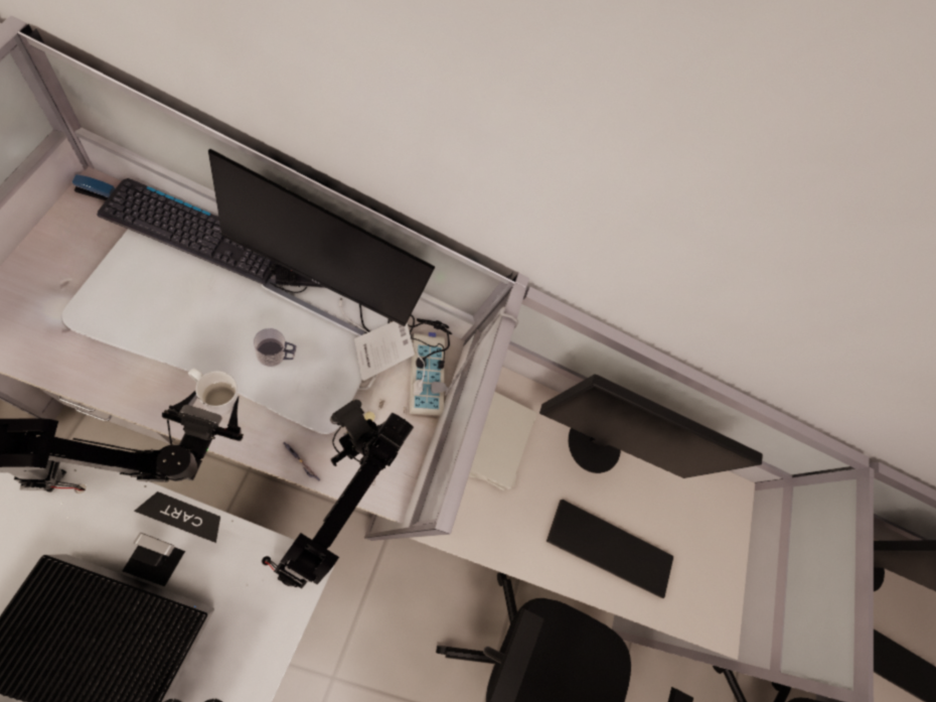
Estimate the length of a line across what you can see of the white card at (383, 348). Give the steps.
Physical span ≈ 11.9 cm
Endpoints: (375, 329), (391, 366)
Span in pixels = √((391 - 375)² + (366 - 329)²) = 40 px
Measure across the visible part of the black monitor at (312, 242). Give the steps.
Physical span ≈ 54.5 cm
Endpoints: (214, 191), (419, 298)
Span in pixels = √((419 - 214)² + (298 - 191)²) = 231 px
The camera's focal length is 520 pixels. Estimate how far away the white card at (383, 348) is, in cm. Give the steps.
Depth = focal length · physical span / span in pixels = 520 · 11.9 / 40 = 154.7 cm
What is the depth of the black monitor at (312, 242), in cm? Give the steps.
Depth = focal length · physical span / span in pixels = 520 · 54.5 / 231 = 122.7 cm
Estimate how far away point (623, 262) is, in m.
1.19
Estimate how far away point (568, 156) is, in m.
0.98
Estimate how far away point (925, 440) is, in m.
1.46
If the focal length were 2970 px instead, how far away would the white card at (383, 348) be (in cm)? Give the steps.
Depth = focal length · physical span / span in pixels = 2970 · 11.9 / 40 = 883.6 cm
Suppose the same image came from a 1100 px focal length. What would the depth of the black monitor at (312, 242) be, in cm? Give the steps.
Depth = focal length · physical span / span in pixels = 1100 · 54.5 / 231 = 259.5 cm
